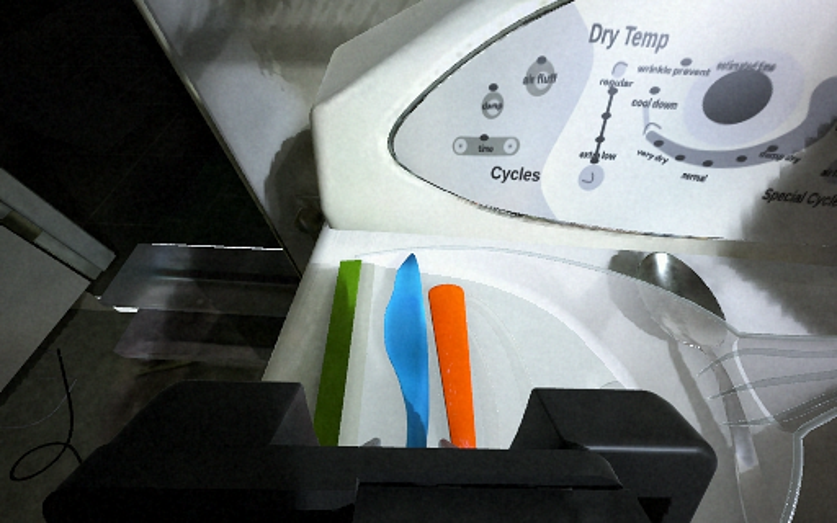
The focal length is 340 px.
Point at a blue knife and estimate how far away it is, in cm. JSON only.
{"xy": [404, 309], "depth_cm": 20.0}
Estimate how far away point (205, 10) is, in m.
0.44
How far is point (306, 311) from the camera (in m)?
0.22
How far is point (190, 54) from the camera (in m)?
0.49
